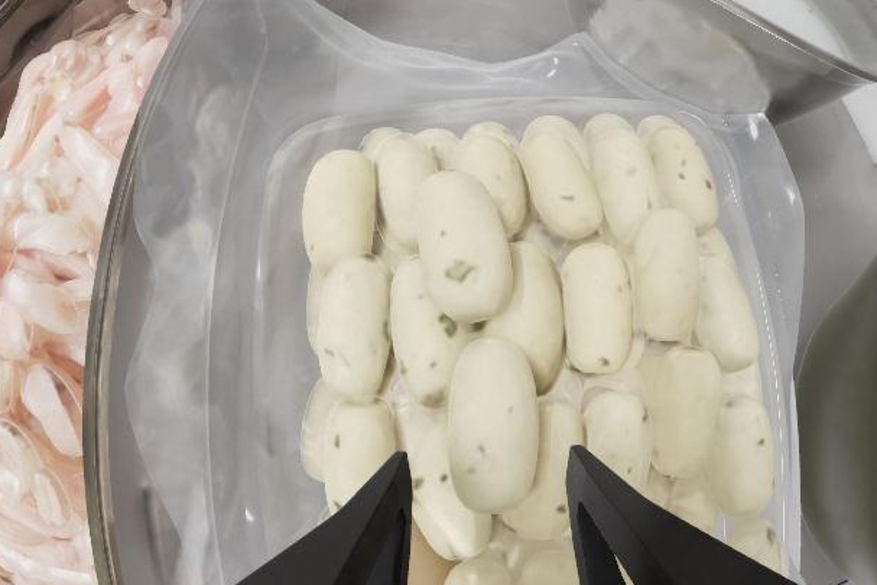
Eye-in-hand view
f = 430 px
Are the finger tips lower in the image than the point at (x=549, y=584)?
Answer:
No.
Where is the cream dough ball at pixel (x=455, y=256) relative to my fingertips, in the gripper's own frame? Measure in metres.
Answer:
Shift 0.009 m to the left, 0.041 m up and 0.052 m forward.
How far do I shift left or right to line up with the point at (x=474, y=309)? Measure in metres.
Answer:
Just about 0.003 m to the left.
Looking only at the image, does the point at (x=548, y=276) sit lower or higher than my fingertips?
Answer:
In the image, the point at (x=548, y=276) appears higher than the fingertips.
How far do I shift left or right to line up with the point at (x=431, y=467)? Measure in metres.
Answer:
Just about 0.020 m to the left.
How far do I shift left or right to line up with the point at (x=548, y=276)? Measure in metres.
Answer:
Just about 0.025 m to the right.
